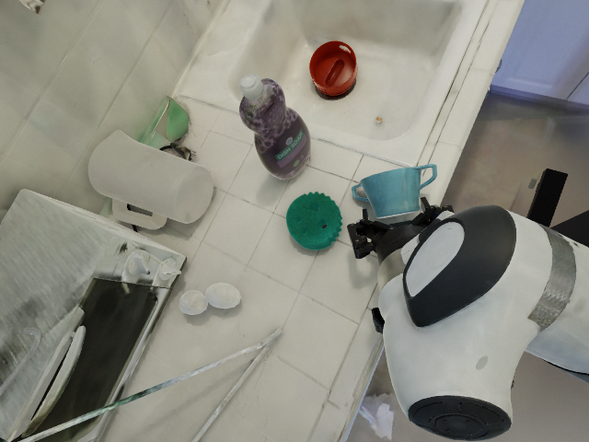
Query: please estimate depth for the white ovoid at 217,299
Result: About 21.4 inches
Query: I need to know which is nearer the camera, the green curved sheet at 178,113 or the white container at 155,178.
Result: The white container
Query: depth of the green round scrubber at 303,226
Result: About 22.3 inches
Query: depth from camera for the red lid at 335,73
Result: About 36.3 inches
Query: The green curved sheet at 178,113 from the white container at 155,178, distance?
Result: About 8.7 inches
